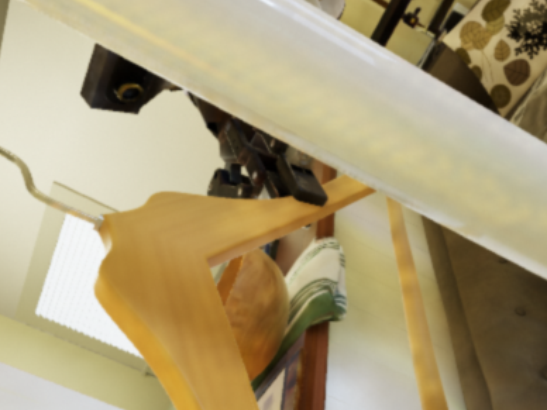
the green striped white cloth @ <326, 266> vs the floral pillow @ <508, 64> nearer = the green striped white cloth
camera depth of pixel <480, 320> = 96 cm
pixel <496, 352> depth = 87 cm
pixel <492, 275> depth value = 104 cm
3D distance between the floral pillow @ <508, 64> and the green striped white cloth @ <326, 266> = 132 cm
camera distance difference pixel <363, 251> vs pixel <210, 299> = 100 cm
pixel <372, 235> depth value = 126 cm
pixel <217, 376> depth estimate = 15 cm
